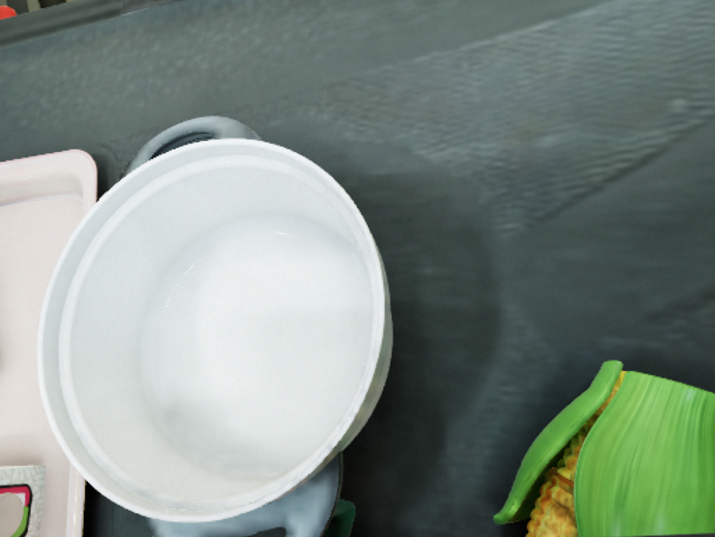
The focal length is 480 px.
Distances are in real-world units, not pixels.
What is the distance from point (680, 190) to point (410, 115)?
0.099m

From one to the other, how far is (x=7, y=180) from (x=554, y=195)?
256 mm

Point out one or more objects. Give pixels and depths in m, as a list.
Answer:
- white pot (282,320): 0.186 m

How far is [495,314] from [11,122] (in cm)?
27.8

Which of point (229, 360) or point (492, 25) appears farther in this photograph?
point (492, 25)

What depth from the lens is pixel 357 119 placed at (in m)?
0.211

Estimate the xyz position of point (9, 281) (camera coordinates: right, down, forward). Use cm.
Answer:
(-17.7, 0.7, 22.5)

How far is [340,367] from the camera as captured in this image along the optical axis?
17.6 cm

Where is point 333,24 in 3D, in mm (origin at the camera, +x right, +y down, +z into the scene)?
(-13, -109, 229)

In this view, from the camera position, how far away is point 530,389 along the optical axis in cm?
16.3

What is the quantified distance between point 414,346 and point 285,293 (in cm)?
5.5

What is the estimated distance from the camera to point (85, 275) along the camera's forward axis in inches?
6.35

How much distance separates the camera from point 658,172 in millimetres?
178

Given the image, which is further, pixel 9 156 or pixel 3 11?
pixel 3 11

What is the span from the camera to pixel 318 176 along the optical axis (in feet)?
0.478

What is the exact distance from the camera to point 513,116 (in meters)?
0.196

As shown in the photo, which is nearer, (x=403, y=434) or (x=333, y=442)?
(x=333, y=442)

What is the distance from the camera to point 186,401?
0.605ft
